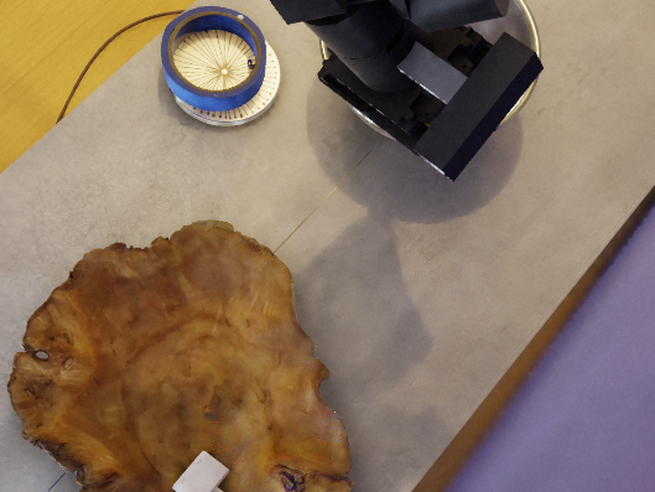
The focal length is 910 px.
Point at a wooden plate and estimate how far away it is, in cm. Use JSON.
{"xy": [185, 315], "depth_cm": 75.6}
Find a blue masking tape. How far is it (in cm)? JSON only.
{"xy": [186, 20], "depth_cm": 82.1}
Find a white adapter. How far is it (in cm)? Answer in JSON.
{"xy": [192, 486], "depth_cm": 71.1}
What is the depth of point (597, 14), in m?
0.927
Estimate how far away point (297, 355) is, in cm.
73.8
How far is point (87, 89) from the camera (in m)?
1.654
